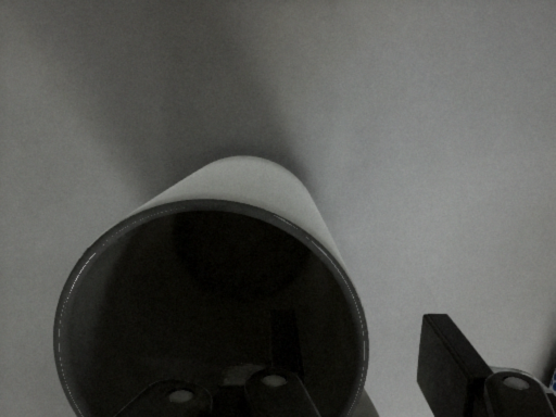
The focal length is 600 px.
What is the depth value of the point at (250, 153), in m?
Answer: Roughly 0.277 m
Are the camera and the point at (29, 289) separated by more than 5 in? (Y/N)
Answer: Y
